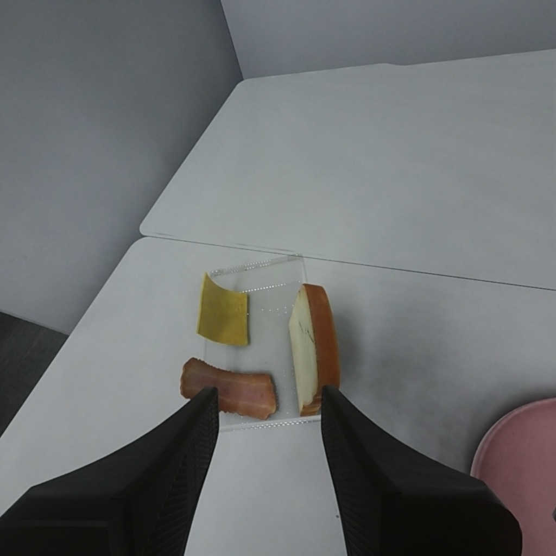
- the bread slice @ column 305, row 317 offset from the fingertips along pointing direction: 11.5cm
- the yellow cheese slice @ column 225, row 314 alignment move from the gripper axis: left by 6.8cm, down by 2.2cm
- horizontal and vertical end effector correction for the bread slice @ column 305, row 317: right by 2.8cm, up by 0.7cm
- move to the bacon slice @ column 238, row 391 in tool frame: left by 4.5cm, down by 10.5cm, forward by 18.4cm
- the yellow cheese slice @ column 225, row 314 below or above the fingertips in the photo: above
